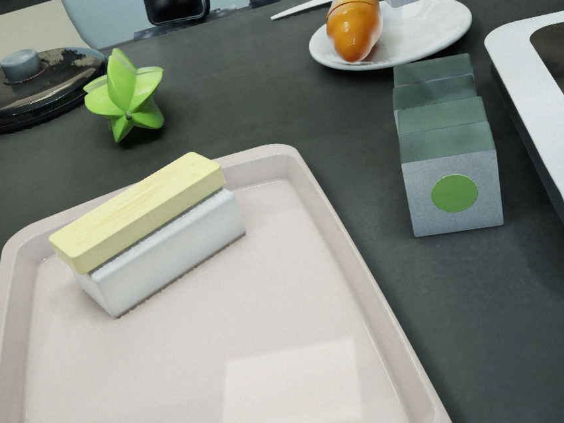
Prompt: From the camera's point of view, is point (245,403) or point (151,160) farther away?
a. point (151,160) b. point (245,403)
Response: a.

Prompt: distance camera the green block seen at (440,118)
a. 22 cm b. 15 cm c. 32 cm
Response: c.

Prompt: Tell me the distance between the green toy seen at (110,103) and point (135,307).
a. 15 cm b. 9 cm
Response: a.

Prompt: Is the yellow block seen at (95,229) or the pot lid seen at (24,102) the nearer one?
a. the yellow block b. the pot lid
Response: a.

